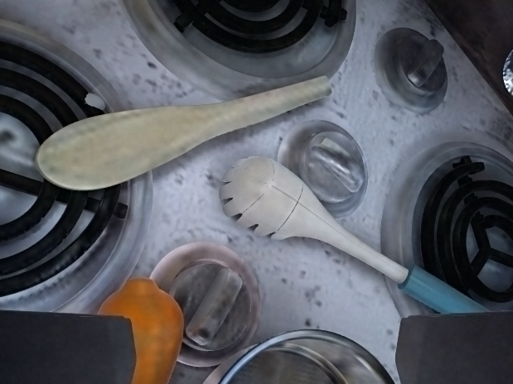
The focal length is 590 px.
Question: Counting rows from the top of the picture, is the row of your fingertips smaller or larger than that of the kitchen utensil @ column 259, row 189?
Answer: larger

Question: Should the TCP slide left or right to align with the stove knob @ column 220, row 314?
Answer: left

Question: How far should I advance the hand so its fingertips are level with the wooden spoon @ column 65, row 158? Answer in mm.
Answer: 113 millimetres

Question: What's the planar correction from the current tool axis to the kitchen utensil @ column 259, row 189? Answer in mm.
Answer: 2 millimetres left and 44 millimetres down

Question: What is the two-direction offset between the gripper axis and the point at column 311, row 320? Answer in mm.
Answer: 23 millimetres right and 111 millimetres down

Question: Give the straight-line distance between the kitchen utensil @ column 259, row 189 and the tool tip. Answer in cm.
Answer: 14.7 centimetres

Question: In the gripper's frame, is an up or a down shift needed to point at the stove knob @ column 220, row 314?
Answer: down

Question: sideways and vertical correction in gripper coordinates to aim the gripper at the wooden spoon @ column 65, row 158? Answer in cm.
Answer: 7.5 centimetres left and 1.6 centimetres down

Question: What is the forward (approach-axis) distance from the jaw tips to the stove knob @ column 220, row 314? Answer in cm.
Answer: 9.7 centimetres

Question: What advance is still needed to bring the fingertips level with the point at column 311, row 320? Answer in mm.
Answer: 129 millimetres

